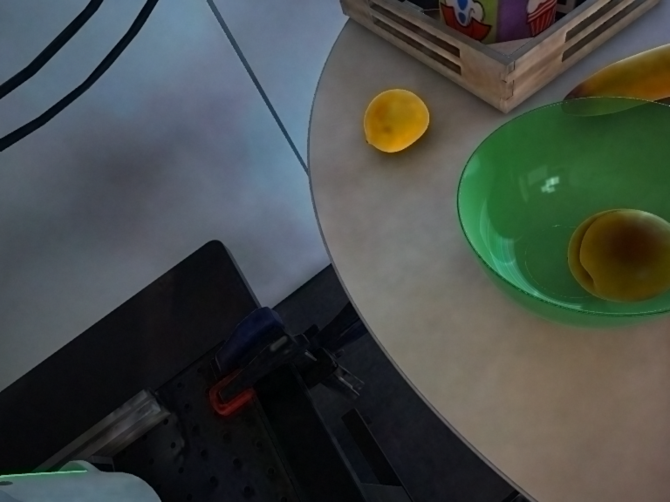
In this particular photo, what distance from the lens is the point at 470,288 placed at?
319mm

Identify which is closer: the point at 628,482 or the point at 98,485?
the point at 628,482

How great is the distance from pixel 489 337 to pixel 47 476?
34.7cm

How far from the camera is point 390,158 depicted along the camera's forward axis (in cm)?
41.0

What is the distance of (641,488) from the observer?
232 millimetres

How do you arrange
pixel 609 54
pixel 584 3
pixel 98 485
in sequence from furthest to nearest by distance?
1. pixel 609 54
2. pixel 584 3
3. pixel 98 485

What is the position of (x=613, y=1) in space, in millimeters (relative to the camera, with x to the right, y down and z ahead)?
(253, -227, 372)

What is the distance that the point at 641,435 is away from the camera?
0.800 ft

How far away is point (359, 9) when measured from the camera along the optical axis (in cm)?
51.3

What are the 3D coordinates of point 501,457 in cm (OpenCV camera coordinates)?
(10.5, 13.1, 26.0)

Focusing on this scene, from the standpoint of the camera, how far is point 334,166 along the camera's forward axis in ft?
1.41

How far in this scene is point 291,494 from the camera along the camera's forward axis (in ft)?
1.11

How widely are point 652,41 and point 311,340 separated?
17.48 inches

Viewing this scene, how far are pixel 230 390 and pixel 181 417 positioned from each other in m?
0.07

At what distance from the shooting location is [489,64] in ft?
1.20

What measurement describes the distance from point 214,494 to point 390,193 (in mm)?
312

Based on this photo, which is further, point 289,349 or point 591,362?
point 289,349
